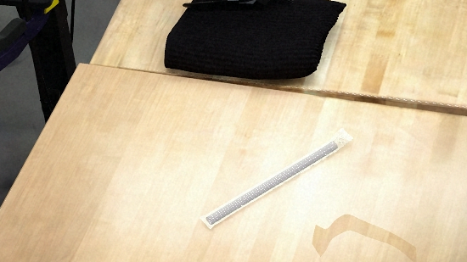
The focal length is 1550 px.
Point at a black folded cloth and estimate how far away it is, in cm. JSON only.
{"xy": [260, 32], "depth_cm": 217.7}
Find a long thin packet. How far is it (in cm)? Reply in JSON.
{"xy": [316, 155], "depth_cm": 201.4}
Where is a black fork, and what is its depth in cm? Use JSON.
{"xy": [187, 4], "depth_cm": 222.6}
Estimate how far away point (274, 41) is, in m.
2.147
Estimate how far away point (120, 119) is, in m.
2.115
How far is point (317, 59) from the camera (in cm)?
216.6
